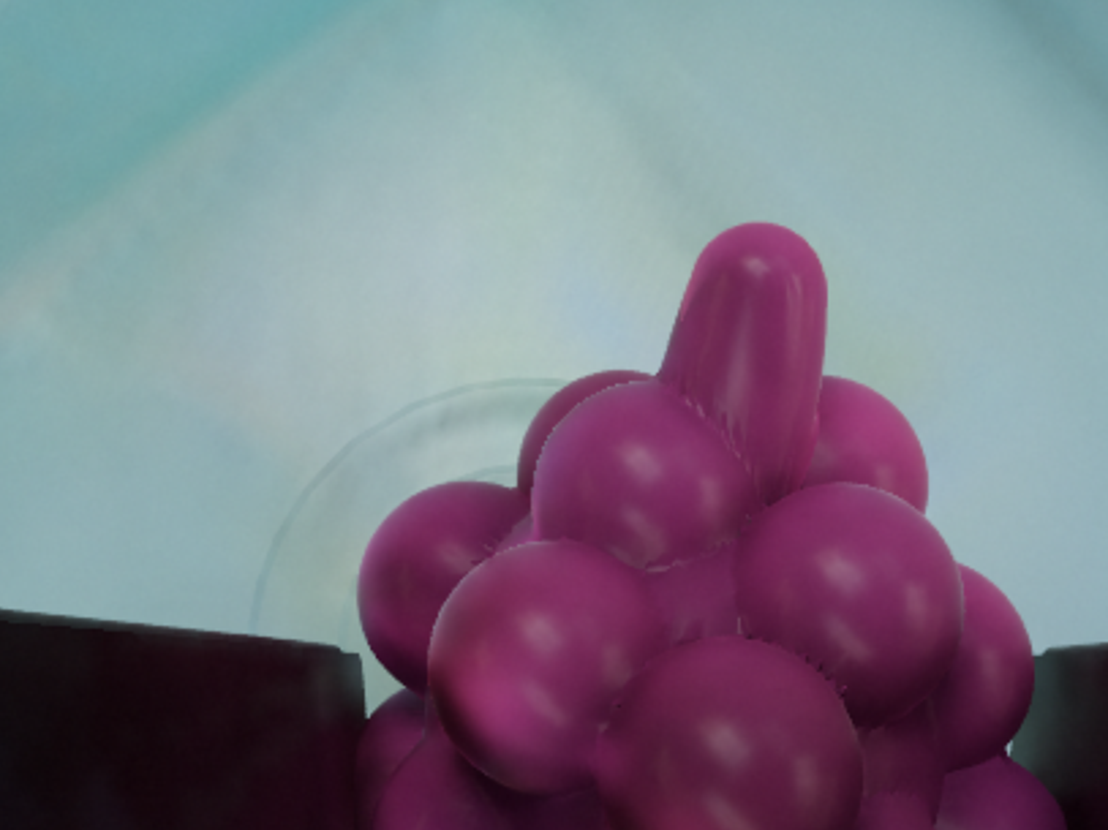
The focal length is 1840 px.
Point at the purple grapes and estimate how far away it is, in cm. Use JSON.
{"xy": [728, 817], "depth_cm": 8.2}
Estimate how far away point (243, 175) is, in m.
0.242
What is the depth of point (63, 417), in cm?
23.6
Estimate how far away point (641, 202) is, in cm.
23.8
